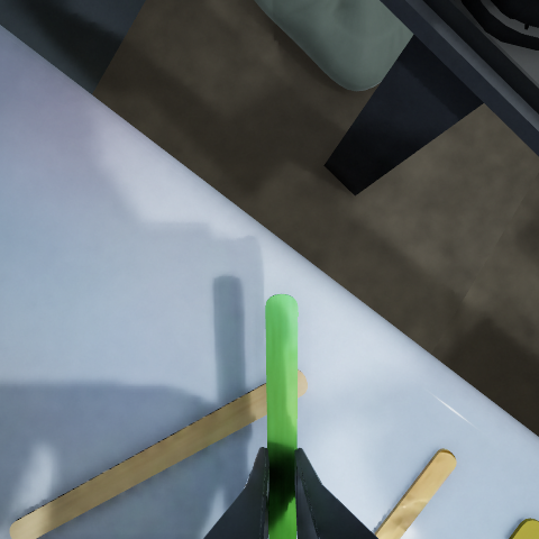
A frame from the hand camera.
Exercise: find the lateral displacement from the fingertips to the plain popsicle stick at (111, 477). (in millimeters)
left 71 mm
